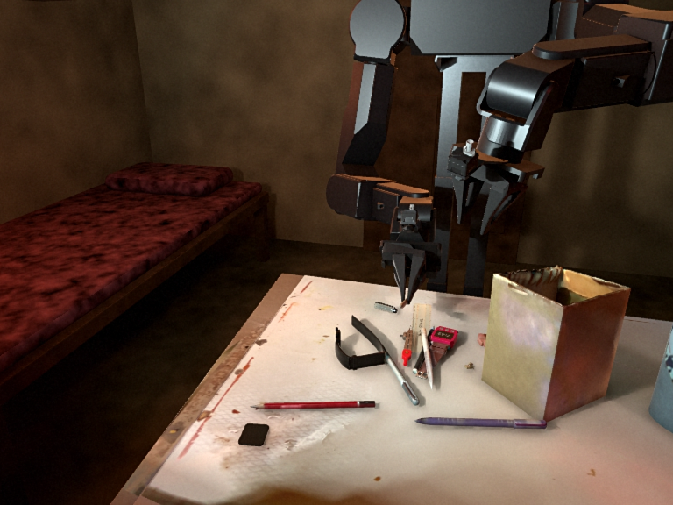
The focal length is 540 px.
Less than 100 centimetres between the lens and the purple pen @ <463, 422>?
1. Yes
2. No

1. Yes

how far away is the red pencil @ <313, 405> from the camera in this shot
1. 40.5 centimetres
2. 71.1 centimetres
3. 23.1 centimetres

2. 71.1 centimetres

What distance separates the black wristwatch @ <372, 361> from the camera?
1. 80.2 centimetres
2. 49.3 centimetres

1. 80.2 centimetres

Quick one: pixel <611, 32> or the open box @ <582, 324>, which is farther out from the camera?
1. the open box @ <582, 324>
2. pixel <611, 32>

2. pixel <611, 32>

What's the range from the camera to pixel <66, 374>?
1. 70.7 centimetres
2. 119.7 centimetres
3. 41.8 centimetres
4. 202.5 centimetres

4. 202.5 centimetres

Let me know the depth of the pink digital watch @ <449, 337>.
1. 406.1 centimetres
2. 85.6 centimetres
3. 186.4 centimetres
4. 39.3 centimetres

2. 85.6 centimetres

